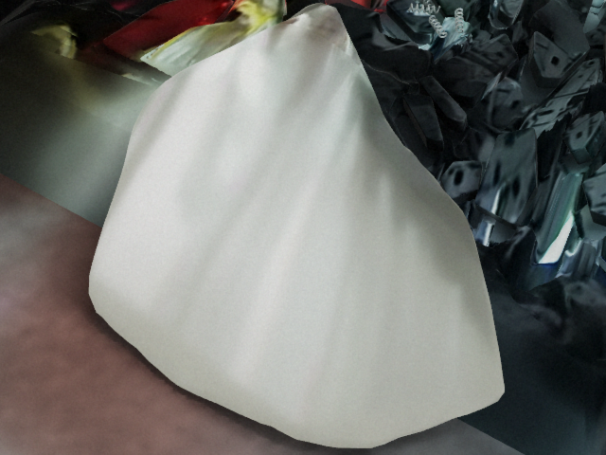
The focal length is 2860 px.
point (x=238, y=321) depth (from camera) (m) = 1.9
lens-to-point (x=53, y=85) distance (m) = 2.1
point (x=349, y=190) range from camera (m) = 1.9
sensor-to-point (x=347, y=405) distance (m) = 1.9
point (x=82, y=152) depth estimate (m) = 2.1
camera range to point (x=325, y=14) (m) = 2.0
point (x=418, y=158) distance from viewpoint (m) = 2.0
